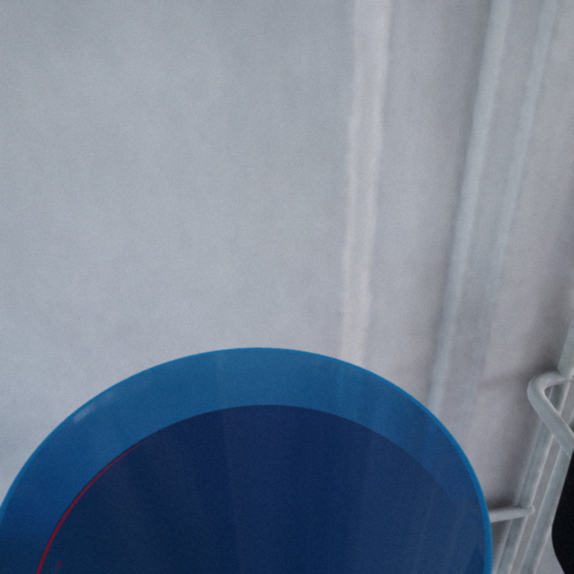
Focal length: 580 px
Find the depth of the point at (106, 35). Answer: 118 mm.
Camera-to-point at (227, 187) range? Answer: 139 mm.
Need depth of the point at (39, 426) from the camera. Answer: 167 mm.
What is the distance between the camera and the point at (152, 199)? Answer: 138 mm.
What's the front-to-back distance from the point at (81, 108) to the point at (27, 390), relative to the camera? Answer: 36 mm.
